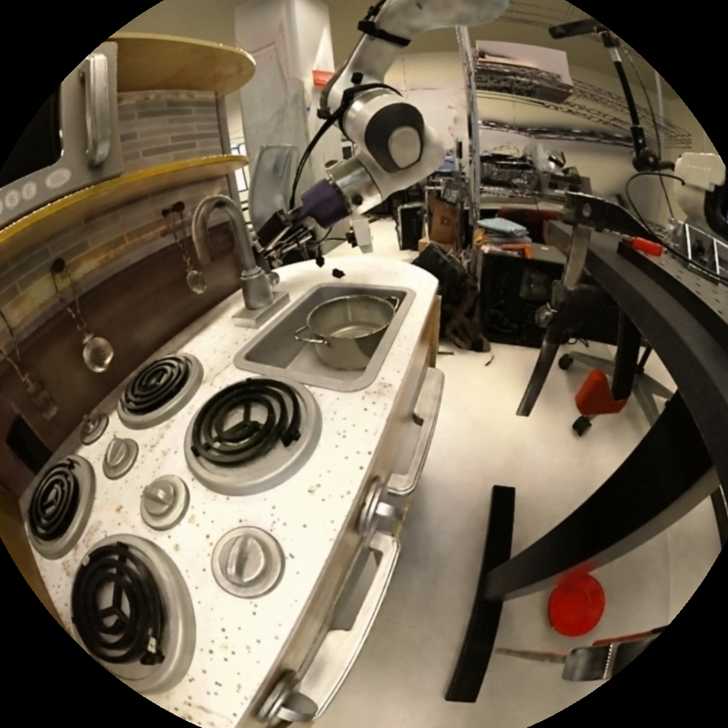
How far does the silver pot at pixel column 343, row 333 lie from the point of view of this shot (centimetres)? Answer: ~47.5 cm.
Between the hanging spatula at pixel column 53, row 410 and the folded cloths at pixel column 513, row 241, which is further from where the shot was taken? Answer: The folded cloths.
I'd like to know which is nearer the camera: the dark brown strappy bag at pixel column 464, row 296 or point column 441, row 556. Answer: Point column 441, row 556.
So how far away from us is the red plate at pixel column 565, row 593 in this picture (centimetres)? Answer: ~39.4 cm.
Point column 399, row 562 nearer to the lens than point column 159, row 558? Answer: No.
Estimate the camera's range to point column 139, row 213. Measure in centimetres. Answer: ~26.2 cm.
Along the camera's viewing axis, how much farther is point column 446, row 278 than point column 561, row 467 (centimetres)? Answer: ~41.7 cm.
